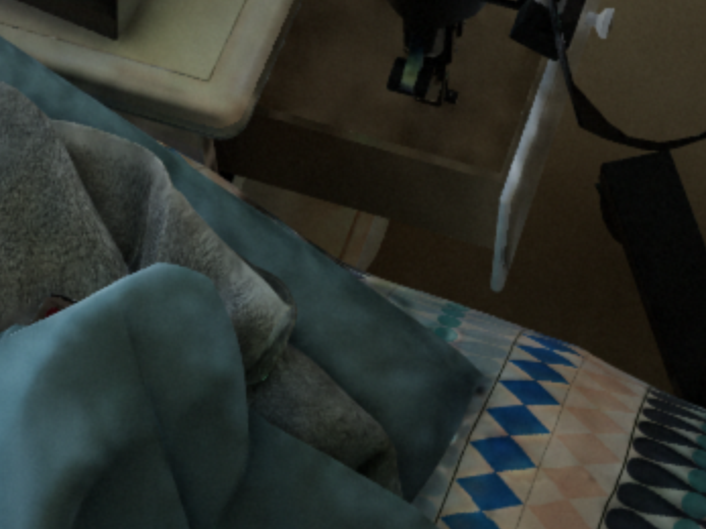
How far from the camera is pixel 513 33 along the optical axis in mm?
1065

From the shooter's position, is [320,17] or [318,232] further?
[318,232]

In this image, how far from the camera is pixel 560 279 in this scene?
1.80 meters

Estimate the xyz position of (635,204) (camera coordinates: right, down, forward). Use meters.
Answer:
(0.280, -0.060, 1.714)

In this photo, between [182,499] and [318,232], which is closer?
[182,499]

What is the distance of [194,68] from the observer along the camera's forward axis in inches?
43.13

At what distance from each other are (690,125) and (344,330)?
0.99m

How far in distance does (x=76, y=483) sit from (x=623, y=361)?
104.3 centimetres

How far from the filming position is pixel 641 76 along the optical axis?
1922 mm

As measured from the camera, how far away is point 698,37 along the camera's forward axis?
76.63 inches

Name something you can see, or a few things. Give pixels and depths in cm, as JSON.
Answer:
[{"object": "blue cloth", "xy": [33, 452], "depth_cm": 79.2}]

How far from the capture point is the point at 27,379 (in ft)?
2.65

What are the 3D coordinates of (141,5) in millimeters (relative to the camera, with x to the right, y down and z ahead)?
(-135, -166, 1120)

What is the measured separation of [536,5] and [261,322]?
0.930 feet

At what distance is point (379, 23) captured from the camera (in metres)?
1.31

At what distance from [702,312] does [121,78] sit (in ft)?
2.47

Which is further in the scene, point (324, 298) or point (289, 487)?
point (324, 298)

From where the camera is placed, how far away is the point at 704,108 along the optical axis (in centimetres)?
190.0
